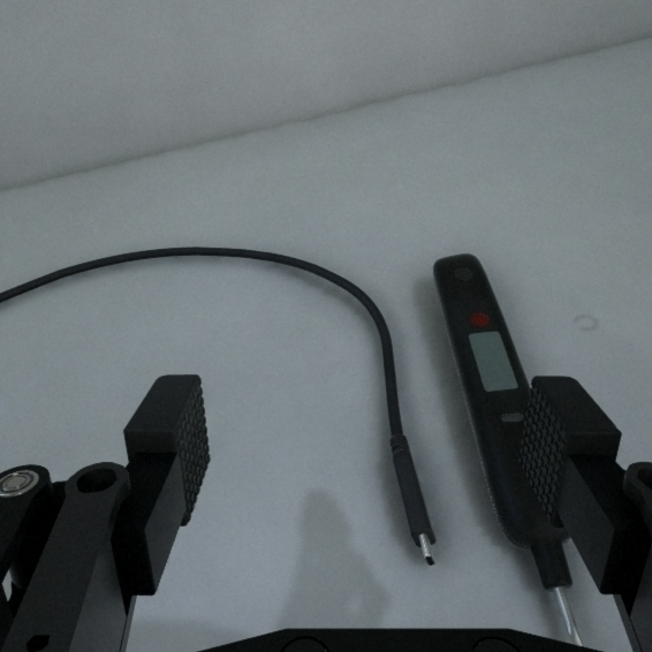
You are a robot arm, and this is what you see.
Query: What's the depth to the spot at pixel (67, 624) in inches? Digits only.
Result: 2
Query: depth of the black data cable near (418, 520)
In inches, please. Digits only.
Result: 7
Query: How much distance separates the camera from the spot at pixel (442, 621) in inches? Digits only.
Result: 6
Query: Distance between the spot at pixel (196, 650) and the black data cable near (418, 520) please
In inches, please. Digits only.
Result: 3
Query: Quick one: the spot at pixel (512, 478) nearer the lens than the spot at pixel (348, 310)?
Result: Yes.
